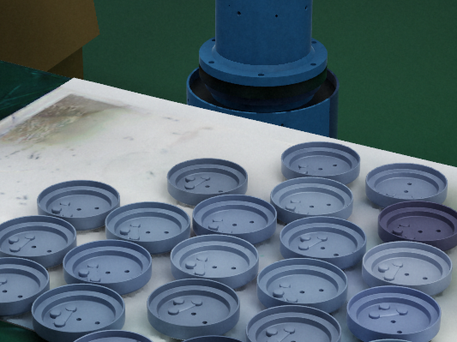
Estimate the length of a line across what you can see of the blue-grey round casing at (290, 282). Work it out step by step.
Actual span ~ 6.6 cm
Edge pixels: (256, 280), (348, 288)
Span in the image = sqrt((348 - 256)**2 + (288 - 280)**2) = 92 px
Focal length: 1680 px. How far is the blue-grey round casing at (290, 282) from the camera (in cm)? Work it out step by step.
Depth = focal length * actual span / span in the image = 1680 * 6.6 / 92 = 120.5 cm
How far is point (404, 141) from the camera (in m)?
3.160
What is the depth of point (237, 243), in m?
1.234
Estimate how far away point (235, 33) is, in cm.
171.2
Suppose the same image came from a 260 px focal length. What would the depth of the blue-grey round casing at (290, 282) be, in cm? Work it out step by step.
Depth = focal length * actual span / span in the image = 260 * 6.6 / 92 = 18.7 cm
